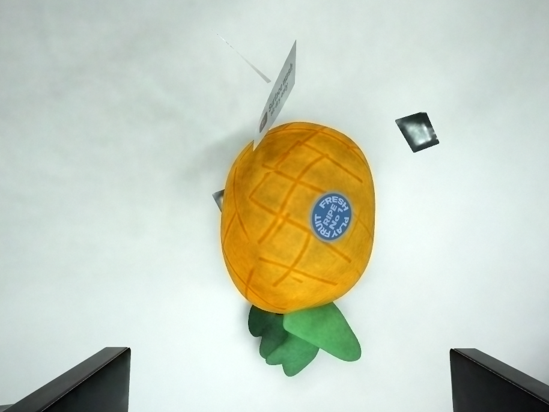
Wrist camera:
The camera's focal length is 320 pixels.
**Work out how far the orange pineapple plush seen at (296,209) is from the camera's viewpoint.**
Approx. 13.5 cm.

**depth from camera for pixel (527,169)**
Approx. 22.5 cm.

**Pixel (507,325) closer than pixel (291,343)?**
No.

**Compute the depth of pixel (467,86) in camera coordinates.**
Approx. 22.4 cm.

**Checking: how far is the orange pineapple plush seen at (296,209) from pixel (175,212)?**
Approx. 11.1 cm.

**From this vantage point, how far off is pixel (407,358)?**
Approx. 22.0 cm.

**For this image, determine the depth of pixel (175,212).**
Approx. 21.6 cm.

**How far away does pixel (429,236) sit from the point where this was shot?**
Approx. 22.2 cm.

